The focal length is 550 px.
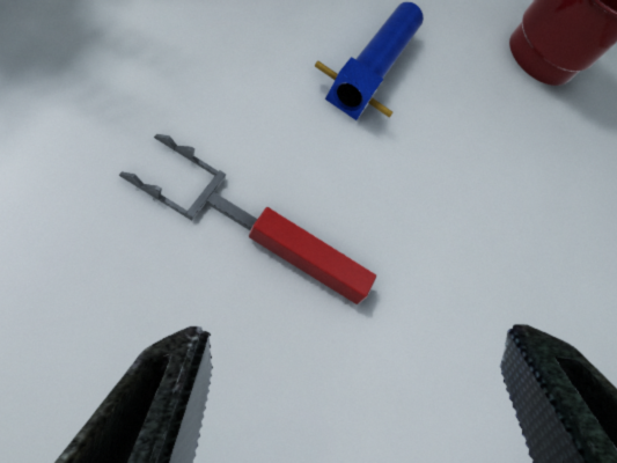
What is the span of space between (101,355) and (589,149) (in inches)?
16.58

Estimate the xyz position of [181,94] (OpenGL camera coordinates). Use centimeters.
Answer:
(-8.5, 9.1, -36.7)

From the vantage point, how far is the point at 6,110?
0.325 m

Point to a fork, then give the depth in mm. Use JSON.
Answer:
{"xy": [325, 269], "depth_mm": 324}

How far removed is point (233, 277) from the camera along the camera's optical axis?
0.322 metres

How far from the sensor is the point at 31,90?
336 mm

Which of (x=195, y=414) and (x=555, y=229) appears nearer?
(x=195, y=414)

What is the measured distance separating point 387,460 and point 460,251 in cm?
15.1

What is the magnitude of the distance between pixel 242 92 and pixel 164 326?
174mm

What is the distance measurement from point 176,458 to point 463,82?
443 mm

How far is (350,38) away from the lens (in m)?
0.440

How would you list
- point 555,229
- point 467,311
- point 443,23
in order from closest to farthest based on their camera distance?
1. point 467,311
2. point 555,229
3. point 443,23

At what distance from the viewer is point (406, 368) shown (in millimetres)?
330

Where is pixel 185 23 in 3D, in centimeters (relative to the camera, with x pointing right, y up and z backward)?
(-8.8, 14.9, -39.5)

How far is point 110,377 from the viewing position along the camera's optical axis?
28.0 centimetres

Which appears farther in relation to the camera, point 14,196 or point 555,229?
point 555,229

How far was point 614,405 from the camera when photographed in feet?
0.251

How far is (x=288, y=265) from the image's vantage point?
13.24 inches
